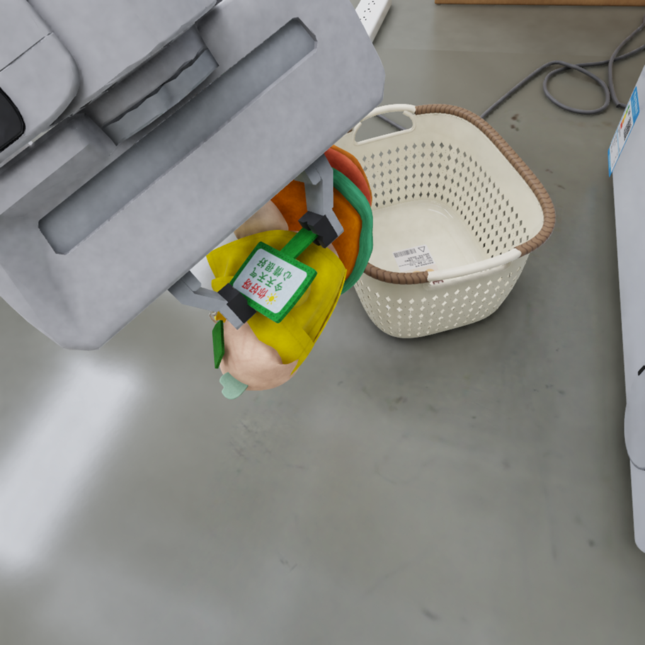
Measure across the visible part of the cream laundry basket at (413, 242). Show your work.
True size ≈ 30.3 cm
Edge pixels: (434, 103), (465, 325)
Size in pixels = √((465 - 434)² + (325 - 103)²) = 224 px
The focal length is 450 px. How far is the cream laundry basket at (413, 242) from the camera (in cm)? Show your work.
Distance from the camera = focal length × true size / size in pixels = 450 × 30.3 / 224 = 60.9 cm
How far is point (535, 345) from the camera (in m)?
0.552
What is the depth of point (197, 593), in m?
0.437
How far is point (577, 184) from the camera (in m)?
0.704
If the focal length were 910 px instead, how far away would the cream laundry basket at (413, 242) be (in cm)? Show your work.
Distance from the camera = focal length × true size / size in pixels = 910 × 30.3 / 224 = 123.1 cm
